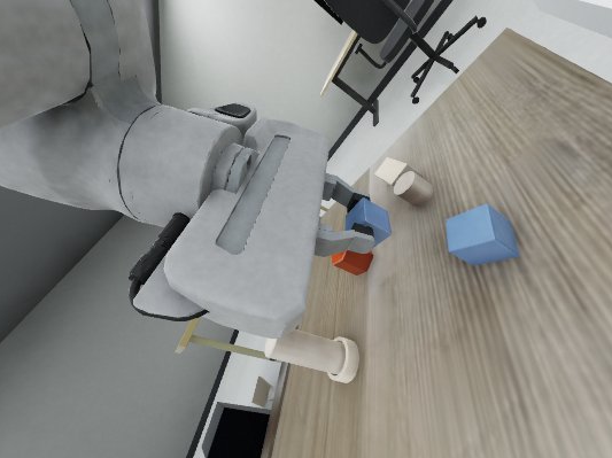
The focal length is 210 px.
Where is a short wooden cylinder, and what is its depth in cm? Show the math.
Pixel: (407, 187)
Edges: (398, 179), (429, 199)
Span in the image = sqrt((429 - 398)^2 + (199 - 179)^2) = 37 px
Physical span: about 3.9 cm
Depth = focal length * physical span / span in the image = 210 * 3.9 / 37 = 22.1 cm
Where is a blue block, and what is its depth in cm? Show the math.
Pixel: (380, 217)
Edges: (350, 211), (390, 235)
Span in the image = sqrt((390 - 350)^2 + (235 - 211)^2) = 47 px
Physical span: about 4.1 cm
Depth = focal length * physical span / span in the image = 210 * 4.1 / 47 = 18.3 cm
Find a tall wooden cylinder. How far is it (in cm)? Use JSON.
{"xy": [315, 351], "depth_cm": 20.4}
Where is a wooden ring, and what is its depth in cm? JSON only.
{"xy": [349, 362], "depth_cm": 21.1}
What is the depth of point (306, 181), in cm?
16.9
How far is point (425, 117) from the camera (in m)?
0.31
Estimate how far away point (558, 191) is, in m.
0.13
